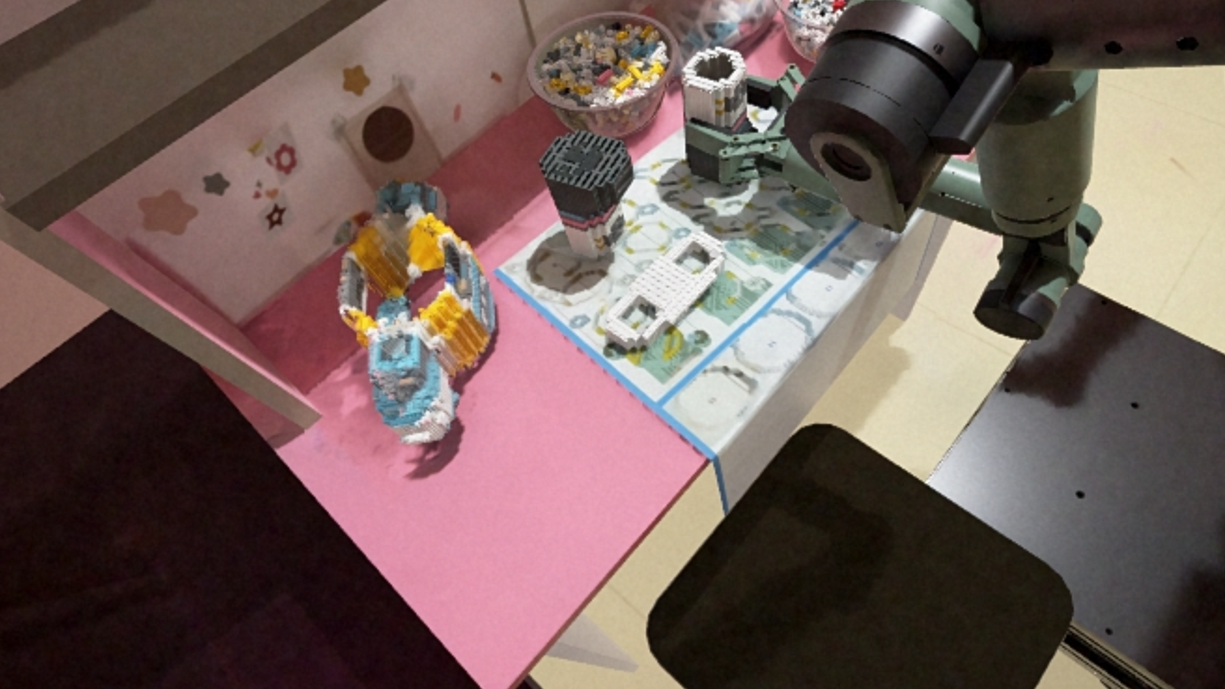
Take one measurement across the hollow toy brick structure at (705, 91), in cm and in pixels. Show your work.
Real size ≈ 6.2 cm
Opposite edges: (681, 93), (746, 89)
Size in pixels = √((746 - 681)² + (93 - 89)²) = 65 px
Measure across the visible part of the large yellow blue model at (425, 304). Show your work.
Real size ≈ 13.7 cm
Opposite edges: (355, 331), (489, 281)
Size in pixels = √((489 - 355)² + (331 - 281)²) = 143 px
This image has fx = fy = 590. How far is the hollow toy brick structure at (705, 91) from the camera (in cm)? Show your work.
Distance from the camera = focal length × real size / size in pixels = 590 × 6.2 / 65 = 56.3 cm
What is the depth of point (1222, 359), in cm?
95.0
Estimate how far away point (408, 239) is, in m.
0.570
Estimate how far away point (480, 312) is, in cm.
55.5
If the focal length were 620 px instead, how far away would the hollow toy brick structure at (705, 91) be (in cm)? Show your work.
Distance from the camera = focal length × real size / size in pixels = 620 × 6.2 / 65 = 59.1 cm
